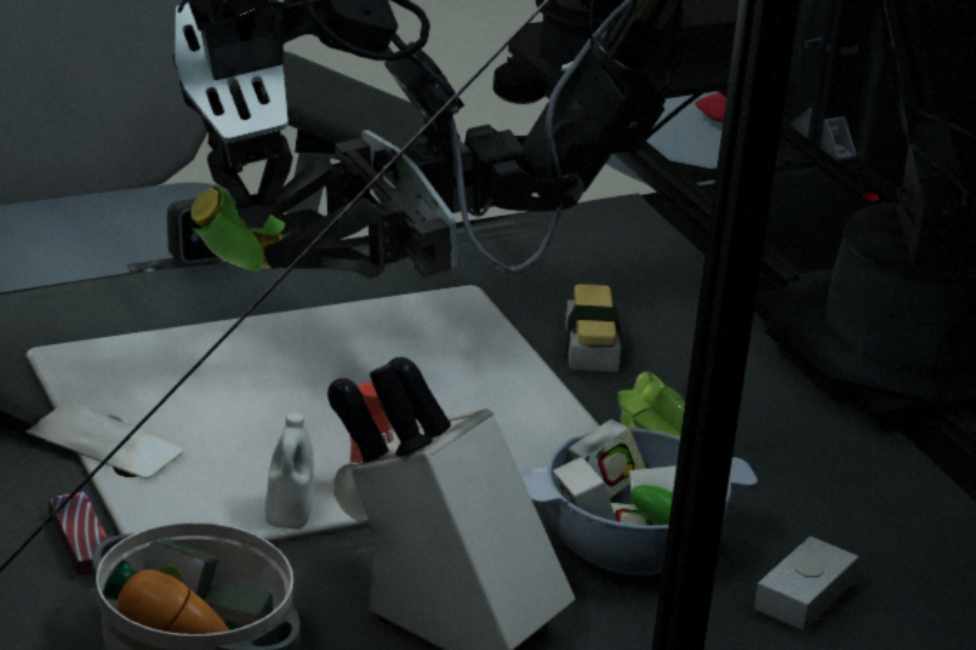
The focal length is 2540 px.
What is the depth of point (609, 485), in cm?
167.2
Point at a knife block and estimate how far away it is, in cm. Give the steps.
Pixel: (466, 496)
Endpoints: (371, 585), (537, 512)
Span in the image = sqrt((537 - 371)^2 + (585 - 512)^2) = 181 px
Real span: about 11.2 cm
Depth = focal length * real span / span in the image = 2540 * 11.2 / 181 = 157.2 cm
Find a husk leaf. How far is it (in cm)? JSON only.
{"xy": [217, 235], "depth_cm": 172.8}
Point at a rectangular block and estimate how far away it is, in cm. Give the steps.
Pixel: (802, 582)
Endpoints: (784, 559), (829, 606)
Span in the image = sqrt((829 - 784)^2 + (606 - 559)^2) = 65 px
Real span: about 4.1 cm
Depth = focal length * real span / span in the image = 2540 * 4.1 / 65 = 160.2 cm
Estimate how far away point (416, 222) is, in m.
1.74
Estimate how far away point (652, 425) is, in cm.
175.2
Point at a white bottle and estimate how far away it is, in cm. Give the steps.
Pixel: (297, 476)
Endpoints: (285, 528), (300, 414)
Span in the image = sqrt((300 - 285)^2 + (528 - 414)^2) = 115 px
Real span: about 7.6 cm
Depth = focal length * real span / span in the image = 2540 * 7.6 / 115 = 167.9 cm
